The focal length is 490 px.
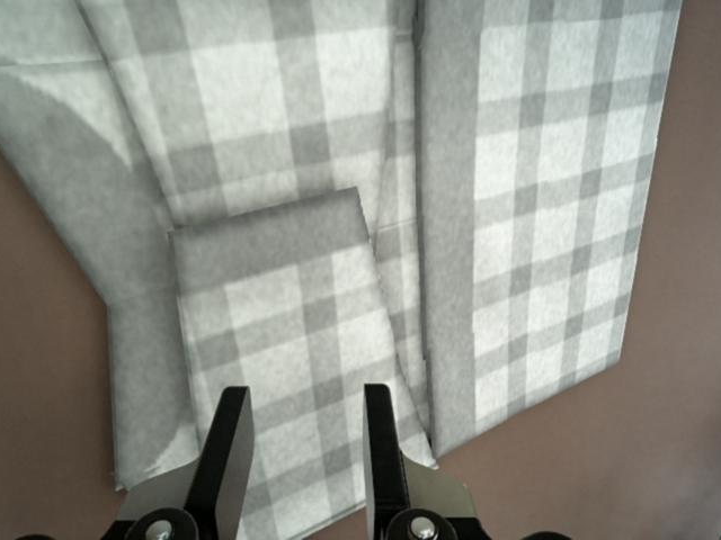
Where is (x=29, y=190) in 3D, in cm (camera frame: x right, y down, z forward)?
(-9.3, -2.2, 13.2)

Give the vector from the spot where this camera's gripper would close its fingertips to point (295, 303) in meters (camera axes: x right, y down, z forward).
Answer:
(-0.010, -0.025, 0.051)

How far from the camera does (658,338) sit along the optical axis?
1.139 feet

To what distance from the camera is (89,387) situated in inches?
6.47

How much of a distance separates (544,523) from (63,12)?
16.10 inches

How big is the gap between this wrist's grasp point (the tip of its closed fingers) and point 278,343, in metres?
0.058

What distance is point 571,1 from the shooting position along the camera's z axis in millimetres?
196

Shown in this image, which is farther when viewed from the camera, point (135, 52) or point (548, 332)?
point (548, 332)

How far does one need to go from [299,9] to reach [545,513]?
1.200 feet

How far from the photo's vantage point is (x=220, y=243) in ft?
0.503

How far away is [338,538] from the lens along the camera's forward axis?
257mm

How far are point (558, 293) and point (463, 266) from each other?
0.232 feet

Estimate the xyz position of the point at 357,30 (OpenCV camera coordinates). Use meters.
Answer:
(-0.001, -0.077, 0.158)

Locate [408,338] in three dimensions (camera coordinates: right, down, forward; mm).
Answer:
(22, 31, 223)

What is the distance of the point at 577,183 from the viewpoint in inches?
9.26

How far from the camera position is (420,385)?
0.782 feet

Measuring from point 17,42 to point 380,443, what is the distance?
132 mm

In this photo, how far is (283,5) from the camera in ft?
0.471

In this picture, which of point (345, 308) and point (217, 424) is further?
point (345, 308)

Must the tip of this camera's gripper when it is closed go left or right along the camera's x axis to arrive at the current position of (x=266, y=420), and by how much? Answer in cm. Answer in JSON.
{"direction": "left", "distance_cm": 2.4}

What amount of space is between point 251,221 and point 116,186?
41mm

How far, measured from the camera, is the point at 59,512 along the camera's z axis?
0.175 meters

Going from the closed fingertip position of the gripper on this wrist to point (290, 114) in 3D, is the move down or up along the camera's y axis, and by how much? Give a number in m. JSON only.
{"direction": "up", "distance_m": 0.088}

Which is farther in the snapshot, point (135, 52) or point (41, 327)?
point (41, 327)

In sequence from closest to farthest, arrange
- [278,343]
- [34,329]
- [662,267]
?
[34,329], [278,343], [662,267]

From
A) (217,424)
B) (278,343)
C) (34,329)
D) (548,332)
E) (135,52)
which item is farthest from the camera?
(548,332)

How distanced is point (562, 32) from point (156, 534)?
21.7 centimetres
